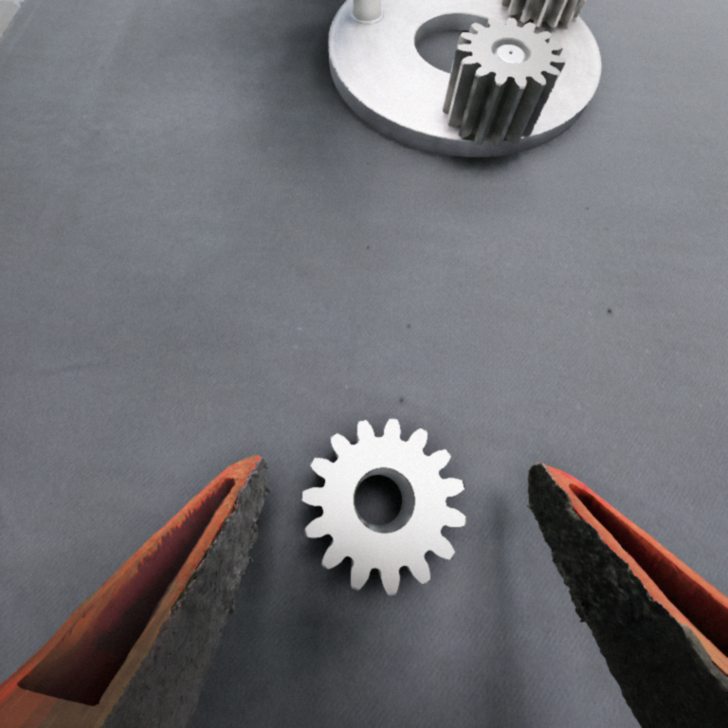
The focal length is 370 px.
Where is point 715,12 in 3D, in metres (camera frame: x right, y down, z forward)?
(0.204, -0.204, 0.214)

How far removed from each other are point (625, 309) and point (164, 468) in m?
0.177

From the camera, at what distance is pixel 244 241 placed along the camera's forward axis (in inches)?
5.93

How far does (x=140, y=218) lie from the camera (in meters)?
0.153

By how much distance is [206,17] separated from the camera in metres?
0.201

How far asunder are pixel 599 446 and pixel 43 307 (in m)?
0.207

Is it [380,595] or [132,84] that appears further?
[132,84]

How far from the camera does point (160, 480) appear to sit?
11.8 centimetres

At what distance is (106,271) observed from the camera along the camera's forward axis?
144 mm

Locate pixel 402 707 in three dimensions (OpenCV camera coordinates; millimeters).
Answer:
(10, 93, 99)

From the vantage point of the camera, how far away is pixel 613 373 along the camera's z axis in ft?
0.441

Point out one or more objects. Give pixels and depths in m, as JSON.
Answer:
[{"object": "gear", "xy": [503, 95], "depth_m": 0.144}]

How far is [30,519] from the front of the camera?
11.3 centimetres

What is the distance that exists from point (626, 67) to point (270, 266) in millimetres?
217

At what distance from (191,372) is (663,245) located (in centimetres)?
19.6

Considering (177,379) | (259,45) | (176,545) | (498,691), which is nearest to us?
(176,545)

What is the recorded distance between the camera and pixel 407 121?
6.51 inches

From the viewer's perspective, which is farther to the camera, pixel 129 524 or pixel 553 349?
pixel 553 349
